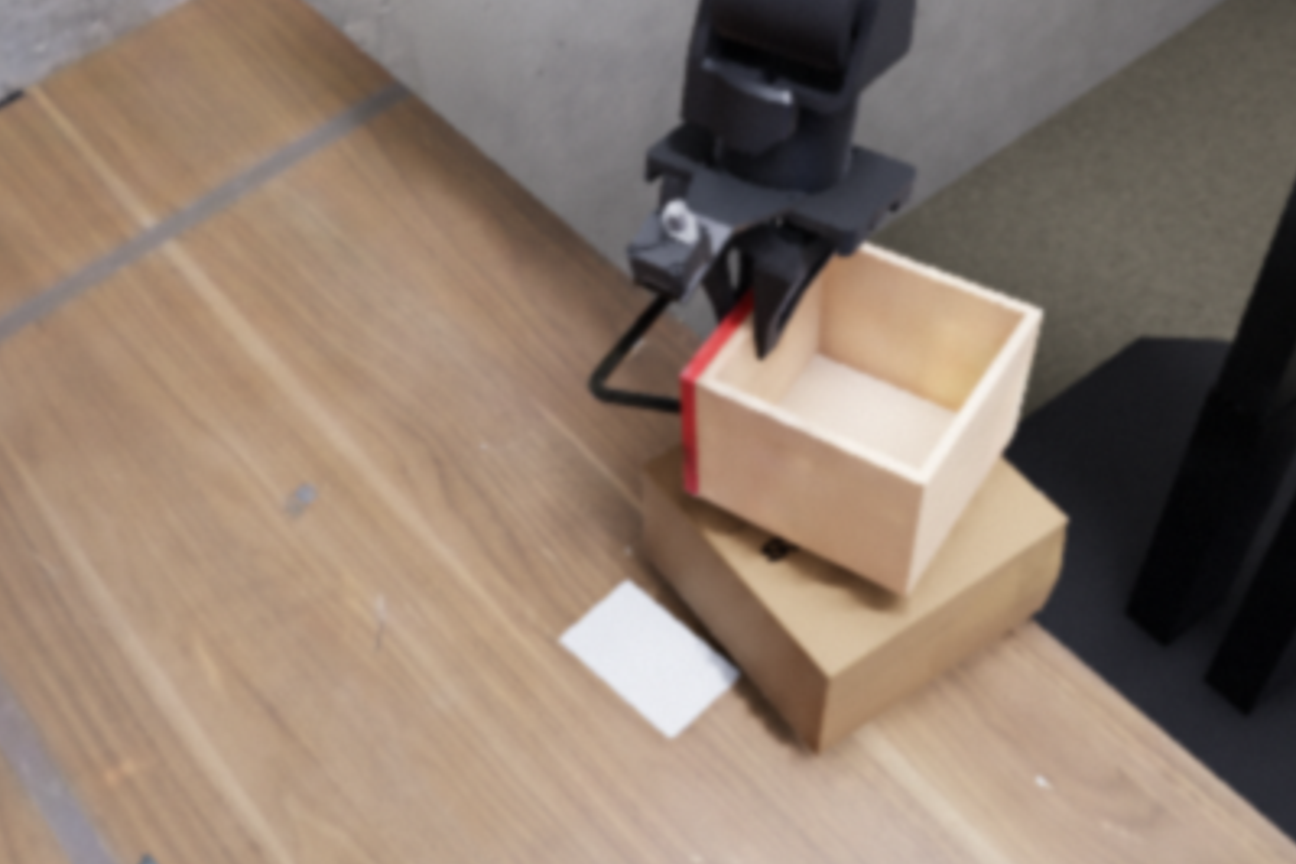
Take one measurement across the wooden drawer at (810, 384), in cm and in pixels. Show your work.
Real size ≈ 14.3 cm
Endpoints: (745, 519), (877, 247)
Apparent size = √((877 - 745)² + (519 - 247)²) = 302 px
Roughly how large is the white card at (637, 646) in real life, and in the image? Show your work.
Real size ≈ 8.6 cm
Endpoints: (594, 608), (706, 707)
Apparent size = √((706 - 594)² + (707 - 608)²) = 149 px
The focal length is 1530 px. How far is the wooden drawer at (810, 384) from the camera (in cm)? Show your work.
Distance = focal length · real size / apparent size = 1530 · 14.3 / 302 = 72.4 cm
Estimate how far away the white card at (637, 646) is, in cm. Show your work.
Distance = focal length · real size / apparent size = 1530 · 8.6 / 149 = 88.3 cm
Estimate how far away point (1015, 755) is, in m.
0.777
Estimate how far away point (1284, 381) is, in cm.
116.1
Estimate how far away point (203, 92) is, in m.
1.185
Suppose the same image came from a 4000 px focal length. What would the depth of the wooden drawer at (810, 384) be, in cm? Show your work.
Distance = focal length · real size / apparent size = 4000 · 14.3 / 302 = 189.4 cm
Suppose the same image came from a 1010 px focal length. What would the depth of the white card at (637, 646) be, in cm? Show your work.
Distance = focal length · real size / apparent size = 1010 · 8.6 / 149 = 58.3 cm
